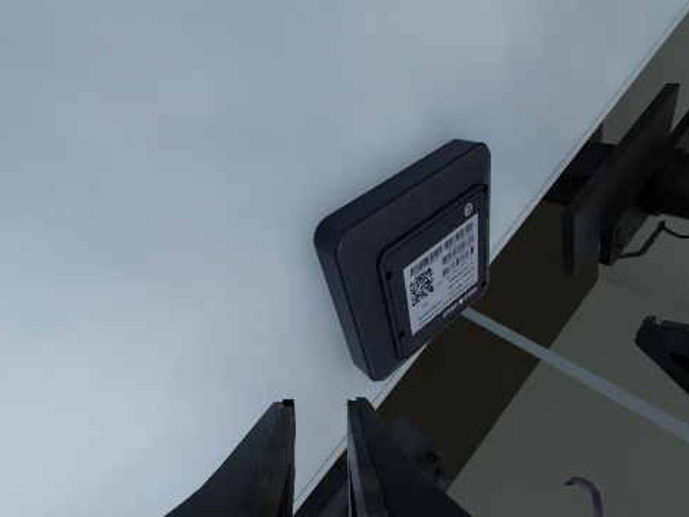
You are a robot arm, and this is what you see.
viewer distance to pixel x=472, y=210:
19 cm.
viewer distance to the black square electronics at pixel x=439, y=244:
19 cm.
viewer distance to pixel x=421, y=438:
34 cm.
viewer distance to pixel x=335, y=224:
16 cm.
